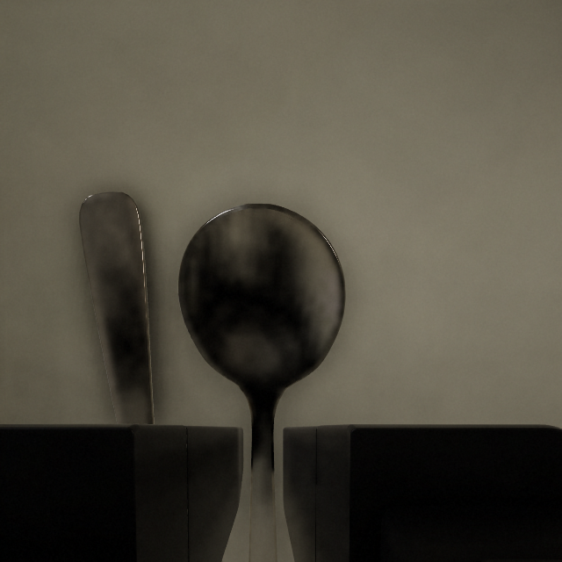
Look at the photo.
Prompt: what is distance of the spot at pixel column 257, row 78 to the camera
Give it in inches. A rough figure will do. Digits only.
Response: 6

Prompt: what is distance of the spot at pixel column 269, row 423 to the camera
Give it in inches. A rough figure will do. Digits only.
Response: 5

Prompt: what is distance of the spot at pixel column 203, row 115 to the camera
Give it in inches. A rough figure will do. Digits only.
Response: 6

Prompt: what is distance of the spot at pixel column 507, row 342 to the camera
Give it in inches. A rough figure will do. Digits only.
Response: 6

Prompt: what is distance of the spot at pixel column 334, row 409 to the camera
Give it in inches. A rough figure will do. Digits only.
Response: 6

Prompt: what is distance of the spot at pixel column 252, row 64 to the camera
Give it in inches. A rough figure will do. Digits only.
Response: 6

